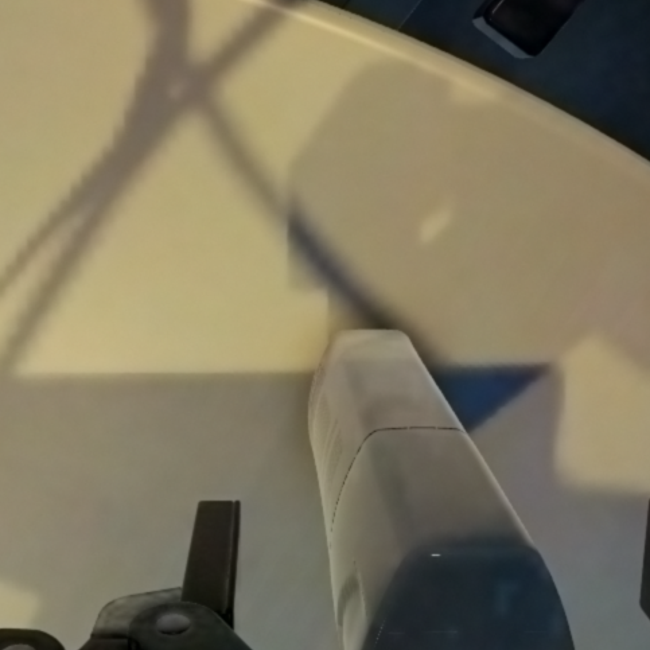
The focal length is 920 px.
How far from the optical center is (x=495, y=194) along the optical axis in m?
0.22

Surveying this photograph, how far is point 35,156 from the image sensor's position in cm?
21.3

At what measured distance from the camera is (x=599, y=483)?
0.792 feet

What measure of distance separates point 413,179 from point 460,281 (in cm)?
2.7

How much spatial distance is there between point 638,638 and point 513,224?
11.9 centimetres

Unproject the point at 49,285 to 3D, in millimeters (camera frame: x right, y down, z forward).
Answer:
(-67, -9, 221)

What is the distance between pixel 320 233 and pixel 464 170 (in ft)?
0.12

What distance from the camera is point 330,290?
8.86 inches

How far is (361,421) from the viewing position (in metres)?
0.16

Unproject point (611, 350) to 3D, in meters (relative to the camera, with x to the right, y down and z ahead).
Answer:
(0.070, 0.006, 0.233)

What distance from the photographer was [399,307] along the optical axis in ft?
0.74

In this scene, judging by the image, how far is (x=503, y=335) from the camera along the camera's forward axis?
230mm

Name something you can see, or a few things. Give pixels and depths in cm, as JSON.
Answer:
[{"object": "white container", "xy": [385, 365], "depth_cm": 19.3}]

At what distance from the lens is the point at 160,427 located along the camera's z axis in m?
0.23

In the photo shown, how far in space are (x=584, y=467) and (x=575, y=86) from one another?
1111 millimetres
